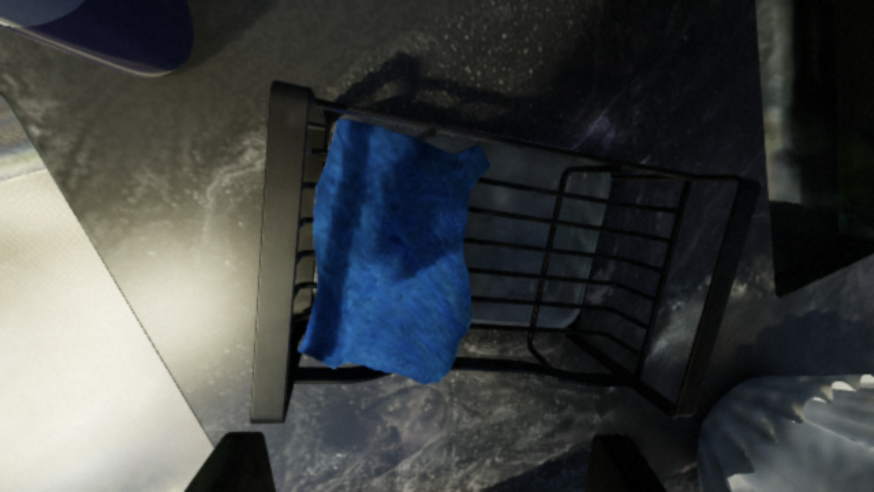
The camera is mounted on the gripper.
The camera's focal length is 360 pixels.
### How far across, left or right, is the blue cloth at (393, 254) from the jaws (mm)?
left by 16 millimetres

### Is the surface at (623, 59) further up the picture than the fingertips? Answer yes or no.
yes

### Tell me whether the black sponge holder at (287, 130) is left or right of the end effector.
left

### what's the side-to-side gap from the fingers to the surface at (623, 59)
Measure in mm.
right by 115 millimetres

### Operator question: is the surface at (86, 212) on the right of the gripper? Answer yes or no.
no

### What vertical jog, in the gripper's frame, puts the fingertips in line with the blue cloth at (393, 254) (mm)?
up by 21 millimetres

